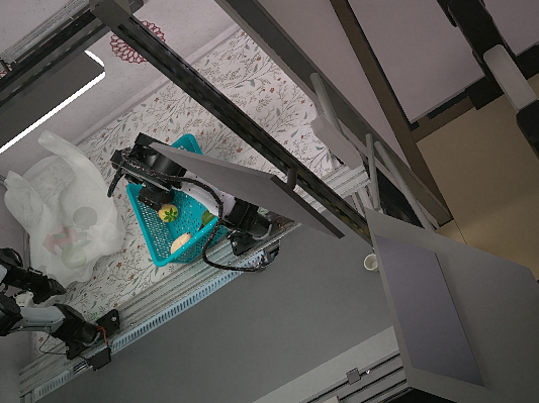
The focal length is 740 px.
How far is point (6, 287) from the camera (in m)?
2.11
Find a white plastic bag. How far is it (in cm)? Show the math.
Position in the image: (75, 207)
Edge pixels: (40, 160), (91, 275)
Apparent span = sqrt((91 - 40)^2 + (275 - 160)^2) = 126 px
Physical span ≈ 38.7 cm
Distance = focal length * physical span / apparent span = 740 * 38.7 / 126 = 227.3 cm
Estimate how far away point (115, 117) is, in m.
2.57
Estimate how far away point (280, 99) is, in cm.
218.1
